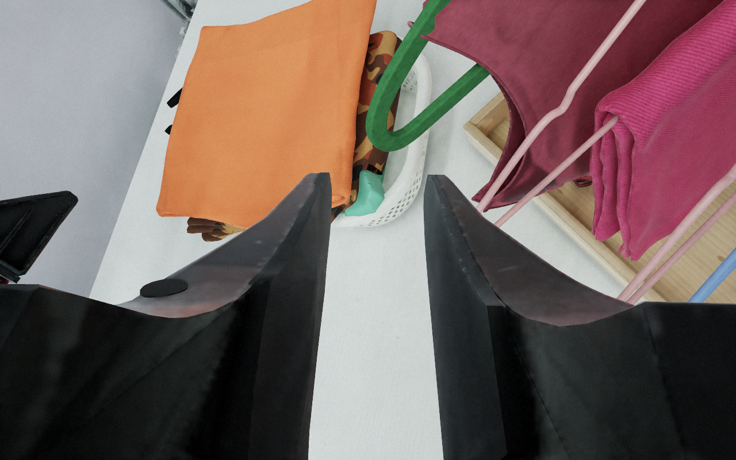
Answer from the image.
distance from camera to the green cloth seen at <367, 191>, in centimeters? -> The green cloth seen at <367, 191> sits about 59.6 cm away.
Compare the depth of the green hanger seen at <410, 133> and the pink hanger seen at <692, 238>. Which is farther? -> The farther one is the green hanger.
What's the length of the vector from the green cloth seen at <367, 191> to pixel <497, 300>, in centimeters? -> Just about 52.5 cm.
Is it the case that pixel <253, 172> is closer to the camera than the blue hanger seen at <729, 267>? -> No.
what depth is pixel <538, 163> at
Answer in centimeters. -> I'd say 38.8 cm.
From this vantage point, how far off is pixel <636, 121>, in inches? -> Approximately 10.6 in.
